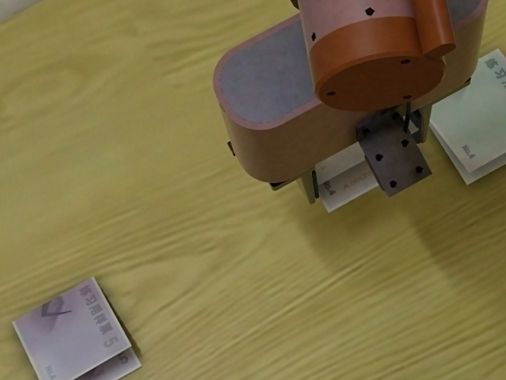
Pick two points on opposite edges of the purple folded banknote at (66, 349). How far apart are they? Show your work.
True span ≈ 5.8 cm
Opposite edges: (34, 368), (117, 321)
Span in the image = √((117 - 34)² + (368 - 321)²) = 95 px
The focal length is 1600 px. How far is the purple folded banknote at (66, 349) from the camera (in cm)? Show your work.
Depth = focal length × true span / span in the image = 1600 × 5.8 / 95 = 97.7 cm
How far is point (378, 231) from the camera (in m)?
1.02
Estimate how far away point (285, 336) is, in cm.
99.9
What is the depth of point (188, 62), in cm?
107.9
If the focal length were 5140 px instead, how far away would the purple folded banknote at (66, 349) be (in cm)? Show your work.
Depth = focal length × true span / span in the image = 5140 × 5.8 / 95 = 313.8 cm
